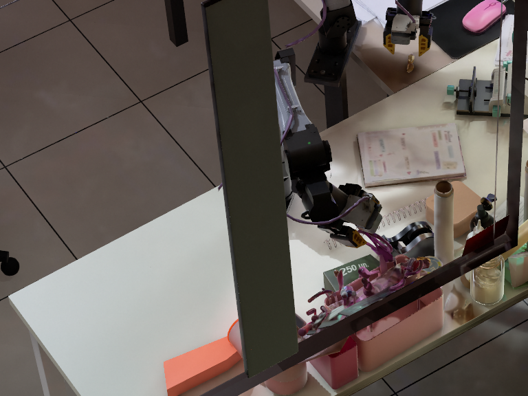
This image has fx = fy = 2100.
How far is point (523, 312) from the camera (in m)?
5.18
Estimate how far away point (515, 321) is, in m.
5.17
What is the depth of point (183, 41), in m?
5.92
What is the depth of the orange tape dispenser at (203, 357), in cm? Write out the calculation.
Actual size ≈ 6.8 cm
Edges: (197, 347), (214, 376)
Size in the image = sqrt((214 - 197)^2 + (376 - 347)^2) = 34 px
Depth = focal length * actual size / size in the image = 2100 * 6.8 / 34 = 420.0 cm
